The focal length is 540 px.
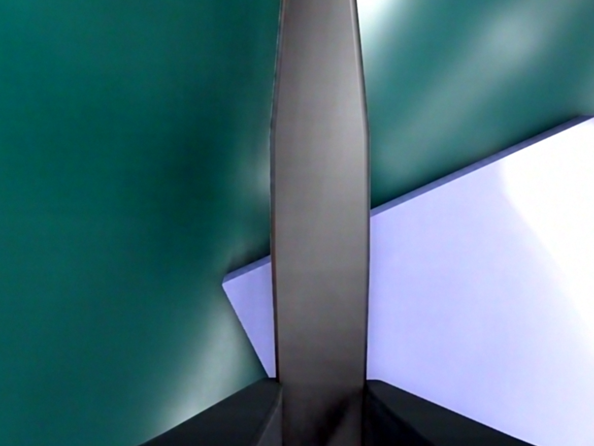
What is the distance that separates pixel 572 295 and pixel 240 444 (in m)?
0.083

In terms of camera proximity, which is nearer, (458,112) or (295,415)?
(295,415)

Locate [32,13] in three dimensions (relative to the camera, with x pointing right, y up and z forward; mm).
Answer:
(-44, 35, 91)

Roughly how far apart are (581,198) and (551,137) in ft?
0.040

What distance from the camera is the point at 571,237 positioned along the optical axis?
95mm

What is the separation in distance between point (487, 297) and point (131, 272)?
65 mm

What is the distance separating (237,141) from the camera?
9.6 cm

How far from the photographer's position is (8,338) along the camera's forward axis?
103 mm

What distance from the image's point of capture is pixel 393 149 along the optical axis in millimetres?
97

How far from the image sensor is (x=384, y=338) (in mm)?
98

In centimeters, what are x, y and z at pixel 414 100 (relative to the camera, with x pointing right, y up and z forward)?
(2.0, 2.1, 9.5)

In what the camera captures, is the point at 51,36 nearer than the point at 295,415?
No

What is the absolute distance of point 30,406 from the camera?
10.6 centimetres

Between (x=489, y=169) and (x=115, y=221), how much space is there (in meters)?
0.066

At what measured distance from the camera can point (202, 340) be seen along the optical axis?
0.340 ft

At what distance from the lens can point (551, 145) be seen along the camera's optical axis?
0.091 metres
